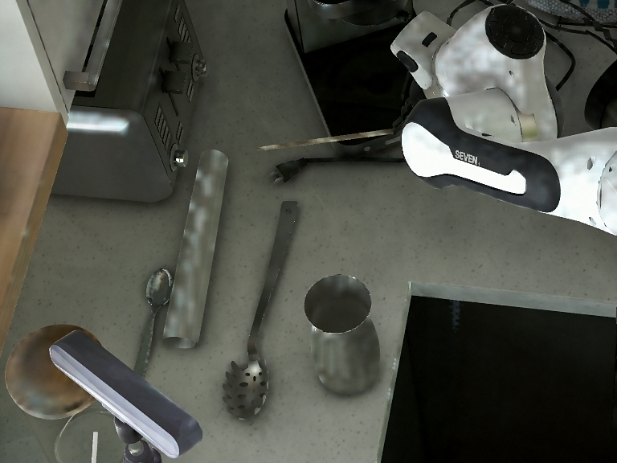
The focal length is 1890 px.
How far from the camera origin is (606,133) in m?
1.914

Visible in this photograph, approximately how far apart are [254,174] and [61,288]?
0.301m

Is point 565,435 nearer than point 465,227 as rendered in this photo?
No

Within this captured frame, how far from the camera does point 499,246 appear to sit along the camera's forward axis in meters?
2.451

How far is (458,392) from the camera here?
2.714 meters

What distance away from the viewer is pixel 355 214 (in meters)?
2.501

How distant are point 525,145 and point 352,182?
59.5 centimetres

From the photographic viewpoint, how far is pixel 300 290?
2.447 metres

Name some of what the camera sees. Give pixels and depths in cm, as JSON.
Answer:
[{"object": "metal pitcher", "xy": [338, 307], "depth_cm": 233.0}, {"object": "wooden skewer", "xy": [332, 138], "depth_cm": 242.0}, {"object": "metal kitchen utensil", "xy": [285, 231], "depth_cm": 249.2}]

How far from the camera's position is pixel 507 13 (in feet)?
6.810

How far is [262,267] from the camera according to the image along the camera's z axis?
8.109ft

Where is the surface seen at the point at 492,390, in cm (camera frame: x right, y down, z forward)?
(26.1, 22.6, 268.9)

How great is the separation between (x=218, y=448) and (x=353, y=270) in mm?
300

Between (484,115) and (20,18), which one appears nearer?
(20,18)

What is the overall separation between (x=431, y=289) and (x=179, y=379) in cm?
34.6

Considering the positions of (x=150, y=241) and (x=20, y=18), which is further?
(x=150, y=241)

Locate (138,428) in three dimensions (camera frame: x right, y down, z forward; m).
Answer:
(-0.156, 0.181, 1.731)

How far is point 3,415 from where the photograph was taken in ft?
7.852
